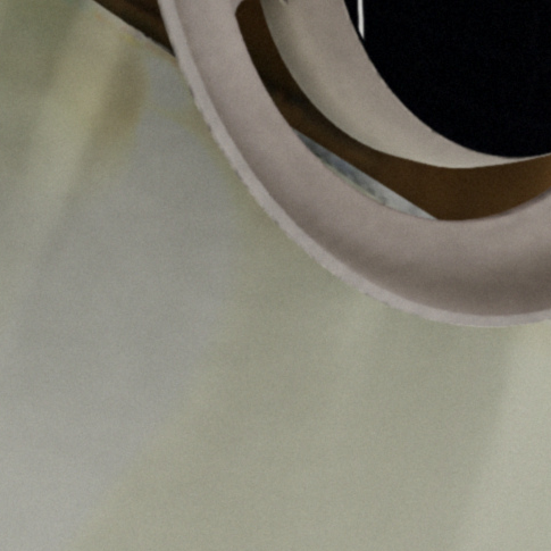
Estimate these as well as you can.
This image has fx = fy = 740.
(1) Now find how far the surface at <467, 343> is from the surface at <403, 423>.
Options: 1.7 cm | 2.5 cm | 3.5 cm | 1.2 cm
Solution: 3.5 cm
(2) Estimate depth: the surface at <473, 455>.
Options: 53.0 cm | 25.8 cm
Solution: 25.8 cm
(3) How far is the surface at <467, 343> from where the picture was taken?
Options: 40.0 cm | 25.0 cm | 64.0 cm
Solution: 25.0 cm
